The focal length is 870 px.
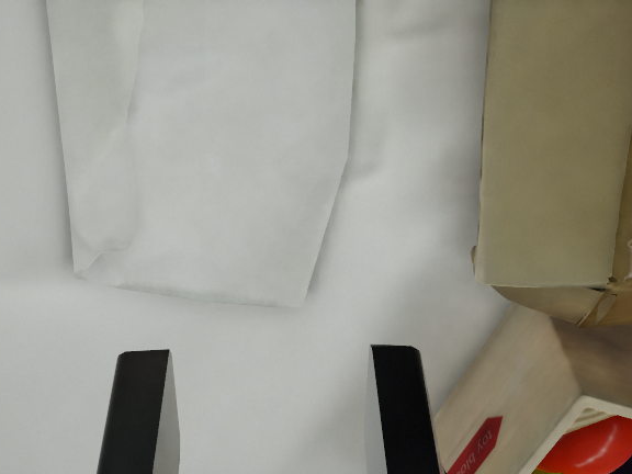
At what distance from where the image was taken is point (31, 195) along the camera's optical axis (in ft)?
0.976

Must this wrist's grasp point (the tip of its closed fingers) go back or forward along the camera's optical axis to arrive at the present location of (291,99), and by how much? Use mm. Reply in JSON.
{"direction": "forward", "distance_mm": 150}

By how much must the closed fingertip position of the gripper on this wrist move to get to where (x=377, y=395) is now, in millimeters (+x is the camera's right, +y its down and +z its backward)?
(14, -3, 15)

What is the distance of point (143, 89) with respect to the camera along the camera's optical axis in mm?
271

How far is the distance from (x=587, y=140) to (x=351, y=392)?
16.3 cm

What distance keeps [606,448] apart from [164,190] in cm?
17.7

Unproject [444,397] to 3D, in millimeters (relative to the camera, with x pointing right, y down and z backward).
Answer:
(54, 67, -366)

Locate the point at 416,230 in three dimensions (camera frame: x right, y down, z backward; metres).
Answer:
(0.036, -0.002, -0.315)

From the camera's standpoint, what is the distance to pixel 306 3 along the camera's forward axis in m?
0.258

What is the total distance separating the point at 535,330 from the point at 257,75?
0.447 ft

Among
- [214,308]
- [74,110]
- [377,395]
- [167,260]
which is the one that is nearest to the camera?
[377,395]

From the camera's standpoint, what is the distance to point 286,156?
0.287 m

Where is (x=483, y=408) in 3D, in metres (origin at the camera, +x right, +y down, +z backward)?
(0.064, 0.066, -0.335)

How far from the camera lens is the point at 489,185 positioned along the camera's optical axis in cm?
24.6

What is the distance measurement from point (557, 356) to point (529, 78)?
0.109m

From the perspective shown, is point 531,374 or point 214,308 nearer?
point 531,374

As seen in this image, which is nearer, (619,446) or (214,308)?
(619,446)

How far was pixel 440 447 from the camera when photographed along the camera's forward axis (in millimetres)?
359

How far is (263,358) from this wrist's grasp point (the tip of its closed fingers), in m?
0.224

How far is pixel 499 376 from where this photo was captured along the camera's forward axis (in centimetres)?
33.0

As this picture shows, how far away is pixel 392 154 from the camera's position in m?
0.296

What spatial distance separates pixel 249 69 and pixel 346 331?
120mm

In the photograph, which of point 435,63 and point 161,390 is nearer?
point 161,390

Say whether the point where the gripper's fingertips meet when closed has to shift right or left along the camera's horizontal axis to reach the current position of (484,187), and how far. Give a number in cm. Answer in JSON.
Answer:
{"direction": "right", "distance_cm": 5.3}

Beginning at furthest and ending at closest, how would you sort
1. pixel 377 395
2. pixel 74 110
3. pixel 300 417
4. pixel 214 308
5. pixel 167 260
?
pixel 300 417
pixel 214 308
pixel 167 260
pixel 74 110
pixel 377 395

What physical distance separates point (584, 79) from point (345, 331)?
14.9 centimetres

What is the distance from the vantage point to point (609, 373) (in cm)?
29.5
